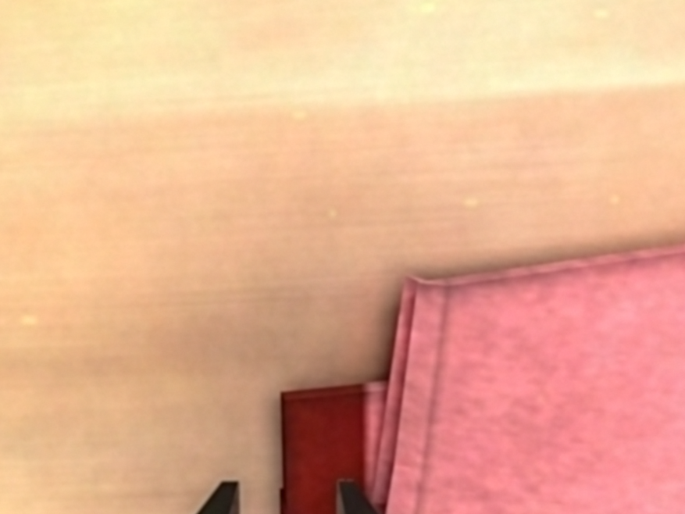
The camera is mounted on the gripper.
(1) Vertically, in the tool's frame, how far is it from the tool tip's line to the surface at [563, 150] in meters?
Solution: up: 0.084
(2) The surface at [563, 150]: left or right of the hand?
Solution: right
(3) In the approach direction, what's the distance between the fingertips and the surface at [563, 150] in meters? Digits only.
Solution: 0.013
